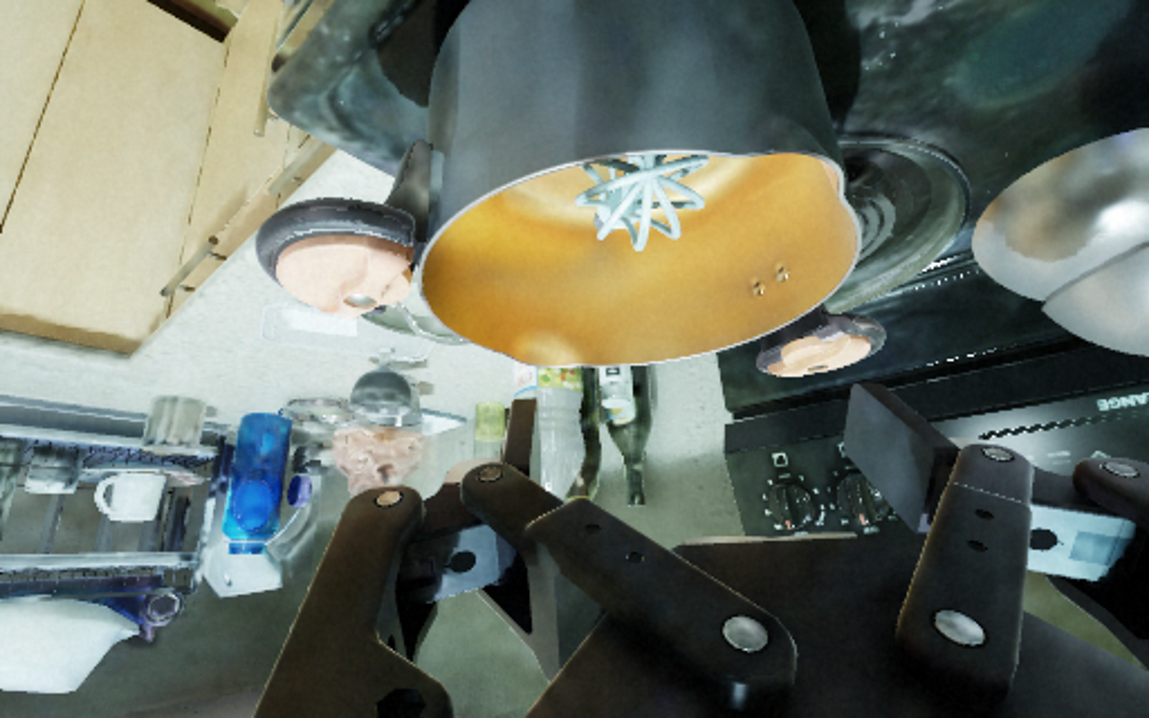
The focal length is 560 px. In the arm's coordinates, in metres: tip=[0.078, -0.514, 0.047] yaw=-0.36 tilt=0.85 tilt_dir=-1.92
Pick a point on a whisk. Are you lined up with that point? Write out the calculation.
Whisk: at (616, 214)
Where the gripper would land, going straight down: (657, 171)
Gap right in the image ~ -0.014 m
Gap up in the image ~ -0.016 m
Image right, in the arm's axes = (cos(yaw), sin(yaw)) = (cos(-0.36), sin(-0.36)) = (0.936, -0.352)
Image up, in the arm's axes = (-sin(yaw), cos(yaw)) = (0.352, 0.936)
Move = gap right * image right + gap up * image up = -0.014 * (0.936, -0.352) + (-0.016) * (0.352, 0.936) = (-0.019, -0.010) m
Goal = tip + move = (0.078, -0.514) + (-0.019, -0.010) = (0.059, -0.524) m
Length of the move = sqrt((-0.019)**2 + (-0.010)**2) = 0.021 m
Lined up (within 0.02 m)? 0.021 >= 0.02, so no
